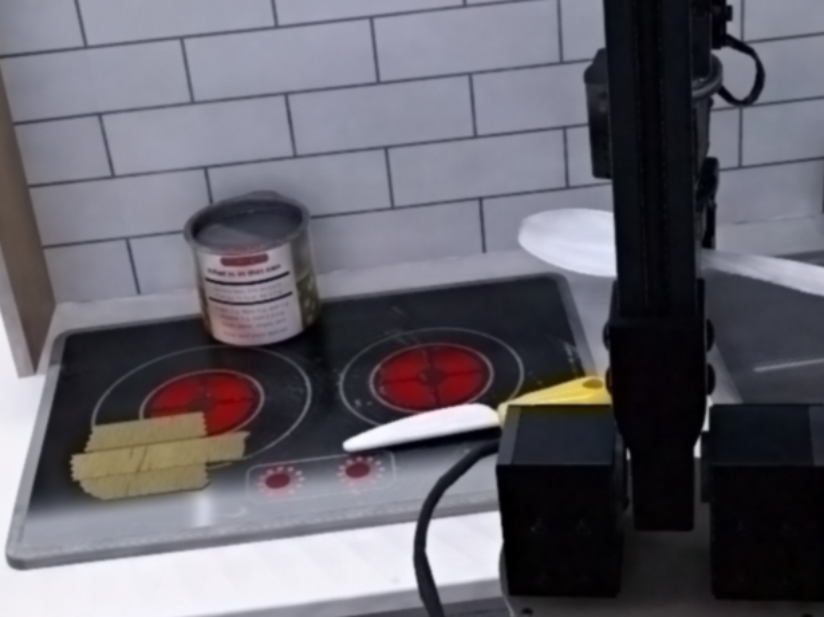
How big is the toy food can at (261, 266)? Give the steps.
Physical size ~ 6.2 cm
Endpoints: (195, 282), (313, 255)
Size in the image = sqrt((313 - 195)**2 + (282 - 255)**2) = 121 px
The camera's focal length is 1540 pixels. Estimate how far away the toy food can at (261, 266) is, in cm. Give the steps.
Depth = focal length * physical size / size in the image = 1540 * 6.2 / 121 = 78.9 cm
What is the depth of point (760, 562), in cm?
43.2
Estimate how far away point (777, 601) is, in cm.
43.9
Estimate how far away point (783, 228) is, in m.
0.872
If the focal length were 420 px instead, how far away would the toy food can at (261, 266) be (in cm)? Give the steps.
Depth = focal length * physical size / size in the image = 420 * 6.2 / 121 = 21.5 cm
